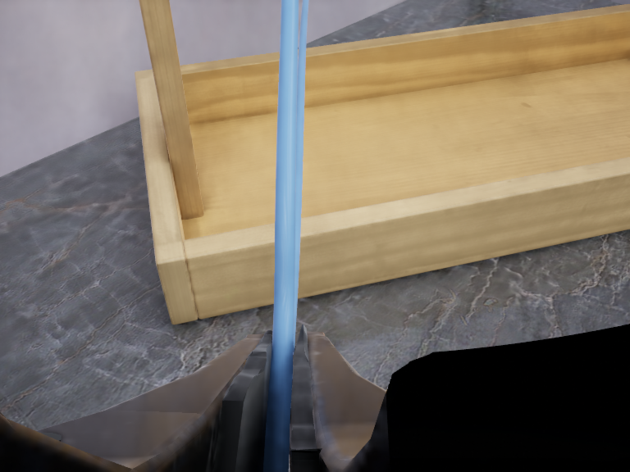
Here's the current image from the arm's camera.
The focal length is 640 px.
In the real scene, the surface at (x=306, y=186) and the thin blue hanger near (x=285, y=229) are separated by 37 cm, point to point.
Depth-wise, of the surface at (x=38, y=395) and the thin blue hanger near (x=285, y=229), the nearer is the thin blue hanger near (x=285, y=229).
Between the surface at (x=6, y=368) and the surface at (x=38, y=395), the distance is 3 cm.
Measured in 3D, the distance from the surface at (x=38, y=192) to the surface at (x=315, y=87) is 24 cm.
The surface at (x=495, y=111) appears at a camera distance of 55 cm.
From the viewpoint of this photo, the surface at (x=223, y=130) is 54 cm away.
Of the surface at (x=315, y=87) and the surface at (x=6, y=368), the one nearer the lens is the surface at (x=6, y=368).
The surface at (x=223, y=130) and the surface at (x=495, y=111) are 24 cm apart.
